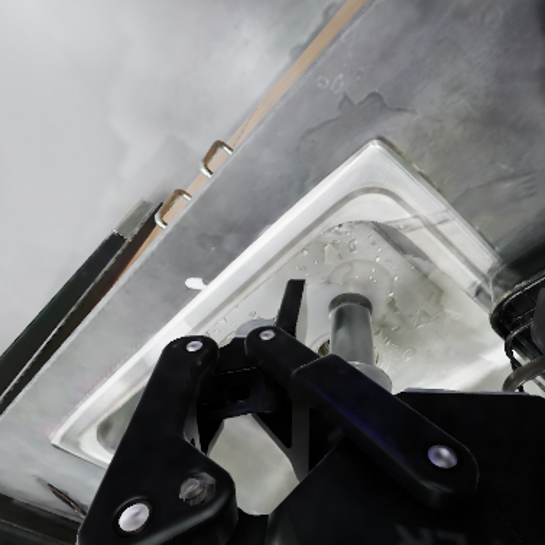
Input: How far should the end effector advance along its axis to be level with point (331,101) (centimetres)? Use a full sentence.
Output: The gripper's remaining advance to be level with point (331,101) is 14.5 centimetres.
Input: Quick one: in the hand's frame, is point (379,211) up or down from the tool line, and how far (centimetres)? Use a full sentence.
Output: In the gripper's own frame, the vertical correction needed to align with point (379,211) is 1.1 centimetres down.
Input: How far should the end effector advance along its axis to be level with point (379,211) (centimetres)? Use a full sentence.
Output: The gripper's remaining advance to be level with point (379,211) is 16.3 centimetres.
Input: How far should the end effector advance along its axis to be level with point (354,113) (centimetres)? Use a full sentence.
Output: The gripper's remaining advance to be level with point (354,113) is 14.7 centimetres.
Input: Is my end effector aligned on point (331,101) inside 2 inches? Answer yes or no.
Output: no
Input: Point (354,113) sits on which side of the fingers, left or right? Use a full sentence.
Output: To line up with point (354,113), the gripper must shift left.
